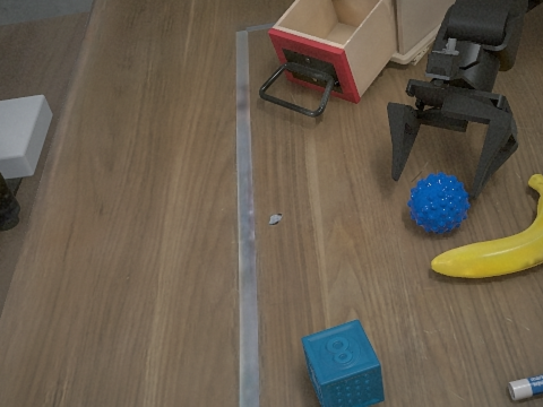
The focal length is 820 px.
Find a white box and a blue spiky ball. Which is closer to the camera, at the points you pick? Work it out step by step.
White box: pixel (11, 121), depth ≈ 116.1 cm
Blue spiky ball: pixel (433, 201), depth ≈ 81.6 cm
Depths: 81.6 < 116.1
Closer: blue spiky ball
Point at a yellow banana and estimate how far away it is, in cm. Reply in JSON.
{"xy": [520, 256], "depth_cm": 77.4}
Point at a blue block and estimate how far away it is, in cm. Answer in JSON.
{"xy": [335, 384], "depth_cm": 68.3}
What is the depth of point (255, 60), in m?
1.15
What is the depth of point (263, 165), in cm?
98.1
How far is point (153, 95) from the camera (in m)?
1.13
